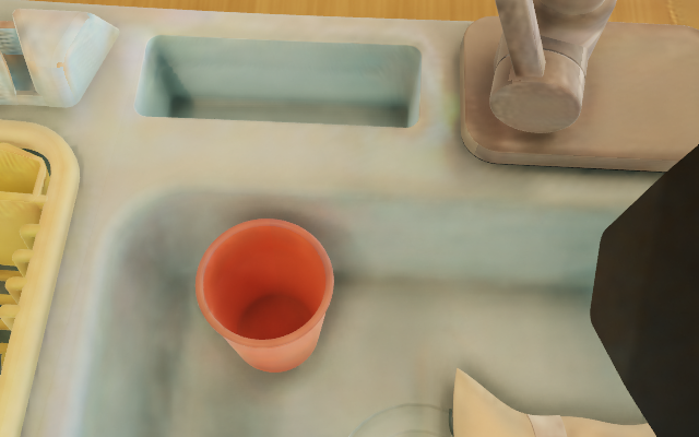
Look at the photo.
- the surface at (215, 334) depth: 285mm.
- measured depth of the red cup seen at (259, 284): 281mm.
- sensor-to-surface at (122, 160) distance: 249mm.
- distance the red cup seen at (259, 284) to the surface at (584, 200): 116mm.
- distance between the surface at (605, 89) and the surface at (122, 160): 158mm.
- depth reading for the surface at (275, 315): 287mm.
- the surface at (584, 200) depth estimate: 247mm.
